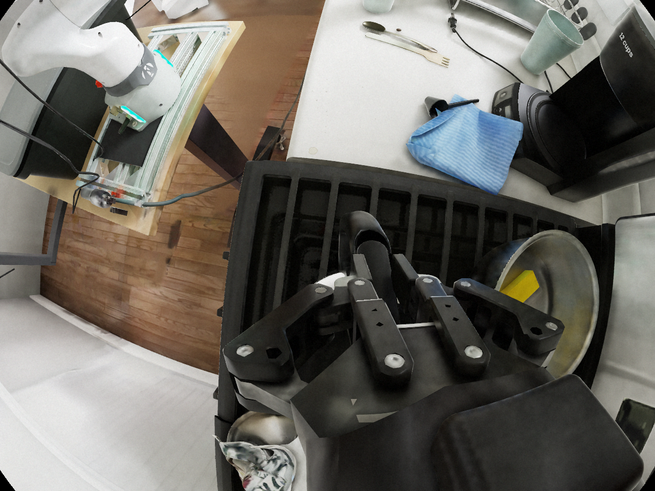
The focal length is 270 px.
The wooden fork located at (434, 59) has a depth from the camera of 14.9 inches.
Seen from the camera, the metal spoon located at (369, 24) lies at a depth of 15.2 inches.
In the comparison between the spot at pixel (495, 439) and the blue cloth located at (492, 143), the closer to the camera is the spot at pixel (495, 439).
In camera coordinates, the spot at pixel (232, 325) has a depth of 13.0 inches.
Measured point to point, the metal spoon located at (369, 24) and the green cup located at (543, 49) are 13.3 inches apart.
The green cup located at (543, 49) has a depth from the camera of 11.9 inches.
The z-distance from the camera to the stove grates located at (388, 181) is 13.3 inches.
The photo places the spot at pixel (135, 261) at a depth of 51.8 inches.
